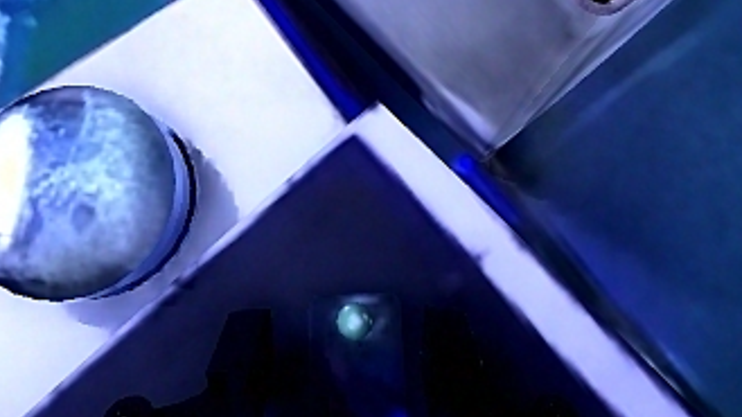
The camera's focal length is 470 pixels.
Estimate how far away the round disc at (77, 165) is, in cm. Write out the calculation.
True size ≈ 5.2 cm
Edges: (77, 85), (77, 301)
Size in the image = 301 − 85 = 216 px
Depth = focal length × true size ÷ size in the image = 470 × 5.2 ÷ 216 = 11.3 cm
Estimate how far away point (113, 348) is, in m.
0.12
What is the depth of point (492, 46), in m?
0.09
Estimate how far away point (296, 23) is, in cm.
14.2
